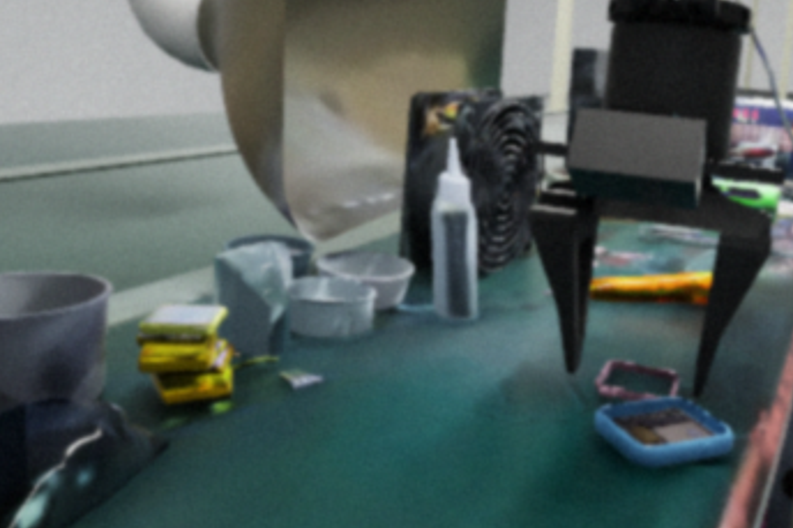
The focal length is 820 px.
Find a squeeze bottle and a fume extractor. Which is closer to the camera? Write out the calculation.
Squeeze bottle: at (448, 217), depth ≈ 44.5 cm
Fume extractor: at (310, 65), depth ≈ 70.3 cm
Depths: 44.5 < 70.3
Closer to the camera: squeeze bottle
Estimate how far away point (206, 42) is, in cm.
62.0
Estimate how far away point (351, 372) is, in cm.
37.1
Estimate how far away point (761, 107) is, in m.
1.090
